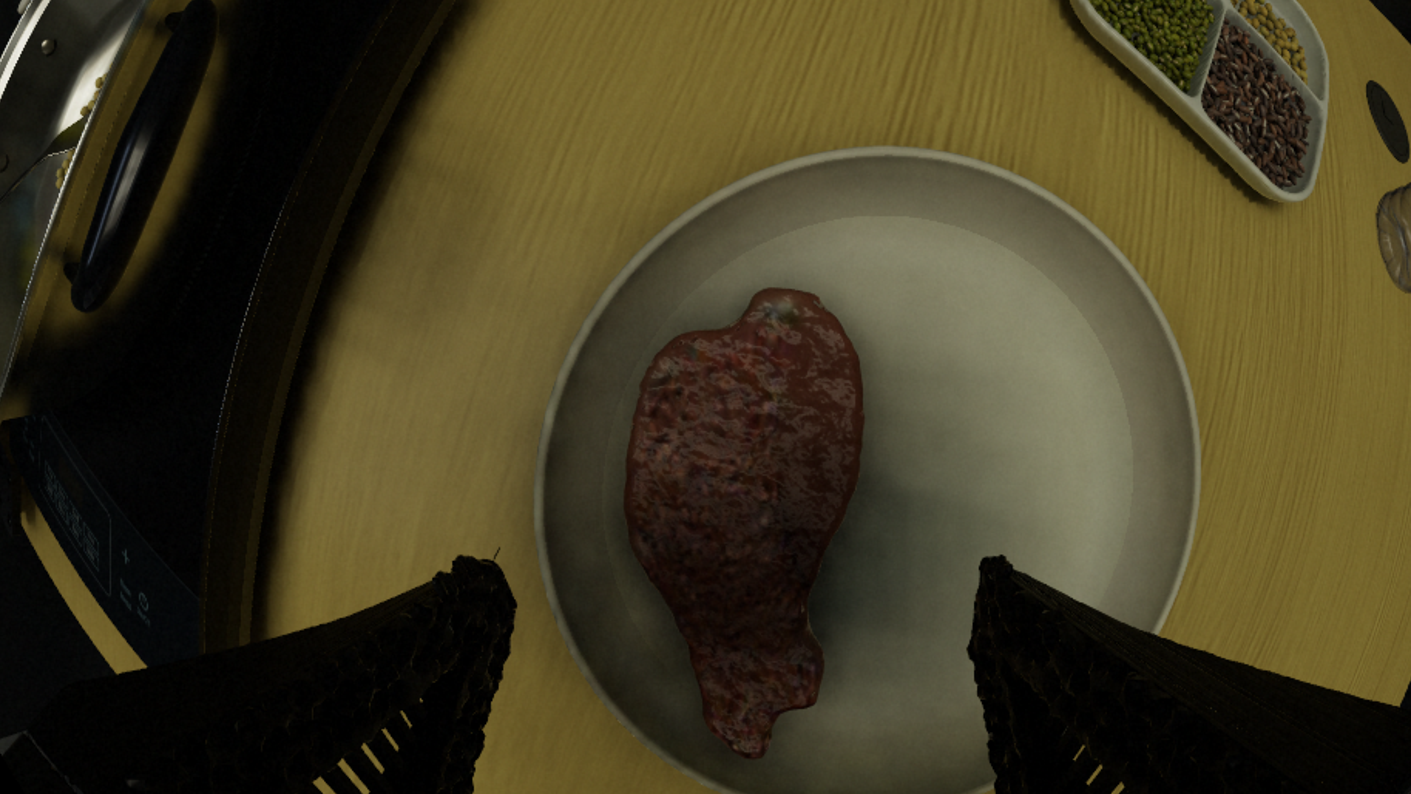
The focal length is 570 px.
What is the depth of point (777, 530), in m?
0.162
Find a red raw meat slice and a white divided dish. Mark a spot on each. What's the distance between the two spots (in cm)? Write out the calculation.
Red raw meat slice: at (718, 485), depth ≈ 16.4 cm
White divided dish: at (1262, 53), depth ≈ 17.0 cm
Difference in the image plane ≈ 32.9 cm
Depth difference = 17.0 − 16.4 = 0.6 cm
Straight-line distance = √(difference in the image plane² + depth difference²) = √(32.9² + 0.6²) = 32.9 cm
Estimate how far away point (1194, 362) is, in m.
0.172
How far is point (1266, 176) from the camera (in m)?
0.163
